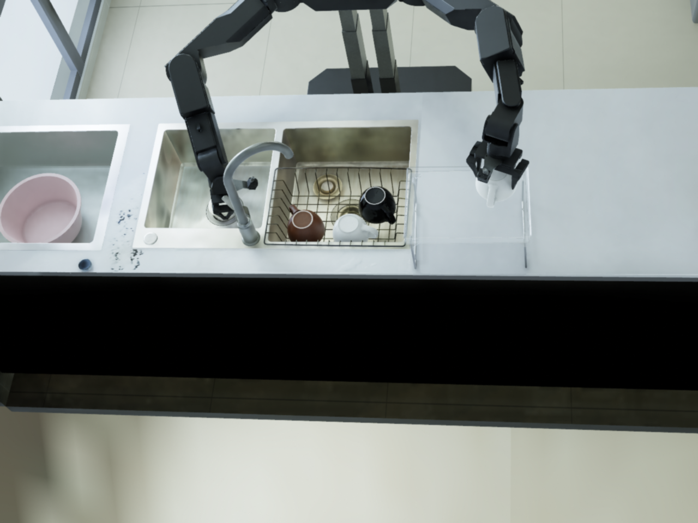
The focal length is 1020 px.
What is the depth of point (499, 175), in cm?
250.4
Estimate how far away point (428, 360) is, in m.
3.154
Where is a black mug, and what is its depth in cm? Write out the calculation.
Location: (374, 200)
Endpoints: (358, 205), (395, 205)
Size in pixels = 395 − 358 = 37 px
Actual size ≈ 10.4 cm
Distance from the camera = focal length × actual size / size in pixels = 1020 × 10.4 / 37 = 286.7 cm
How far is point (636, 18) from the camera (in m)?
4.054
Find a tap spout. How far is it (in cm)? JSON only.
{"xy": [239, 160], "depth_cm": 249.0}
